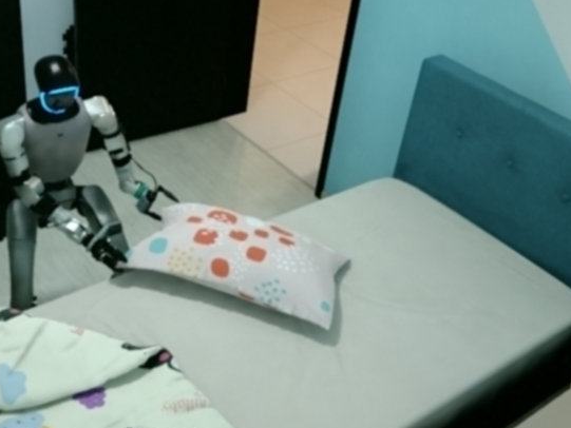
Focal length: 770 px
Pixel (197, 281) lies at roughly 2.3 m from the camera.
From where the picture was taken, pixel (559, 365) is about 2.7 m away.
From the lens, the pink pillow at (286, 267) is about 2.3 m away.
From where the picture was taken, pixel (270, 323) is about 2.3 m away.
